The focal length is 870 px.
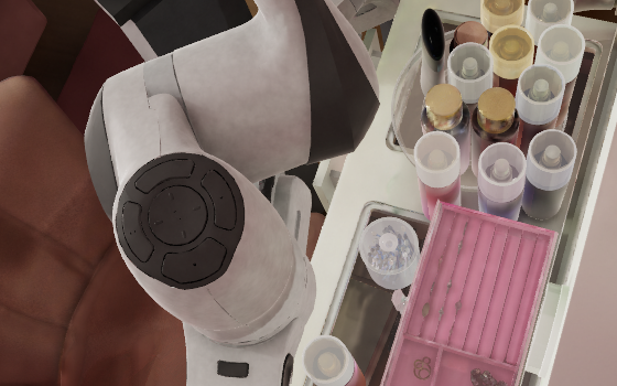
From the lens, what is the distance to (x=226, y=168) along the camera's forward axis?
0.461m

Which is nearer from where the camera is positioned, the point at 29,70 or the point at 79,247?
the point at 79,247

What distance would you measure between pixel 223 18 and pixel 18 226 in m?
0.501

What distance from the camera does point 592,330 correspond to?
0.371 m

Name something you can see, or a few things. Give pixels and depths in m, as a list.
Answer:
- pink jewellery box [448,306]: 0.953 m

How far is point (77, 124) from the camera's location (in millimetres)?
2101

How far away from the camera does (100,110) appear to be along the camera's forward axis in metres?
0.525

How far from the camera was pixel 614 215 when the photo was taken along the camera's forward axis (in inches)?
15.19

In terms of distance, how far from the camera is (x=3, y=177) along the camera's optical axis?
52.10 inches

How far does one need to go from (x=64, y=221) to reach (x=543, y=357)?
45.48 inches

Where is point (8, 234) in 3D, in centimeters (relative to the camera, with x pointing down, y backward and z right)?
(6.5, -137.8, -47.0)

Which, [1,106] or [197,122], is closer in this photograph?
[197,122]

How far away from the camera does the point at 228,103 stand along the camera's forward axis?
51.0cm

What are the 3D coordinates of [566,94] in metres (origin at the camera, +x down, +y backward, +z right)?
(-0.115, -1.010, 0.300)

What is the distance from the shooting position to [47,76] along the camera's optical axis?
7.163 ft

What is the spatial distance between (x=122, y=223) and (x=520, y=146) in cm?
68.4

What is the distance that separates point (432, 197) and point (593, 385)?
2.113 ft

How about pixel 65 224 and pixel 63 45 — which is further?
pixel 63 45
